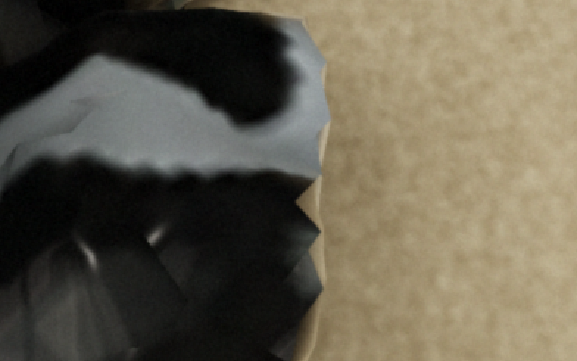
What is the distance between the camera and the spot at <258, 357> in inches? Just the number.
14.0
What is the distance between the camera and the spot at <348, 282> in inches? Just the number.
19.1
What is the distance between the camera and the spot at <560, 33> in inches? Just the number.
20.0
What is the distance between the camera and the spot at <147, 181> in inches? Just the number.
14.7
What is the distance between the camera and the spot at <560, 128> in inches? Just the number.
19.5
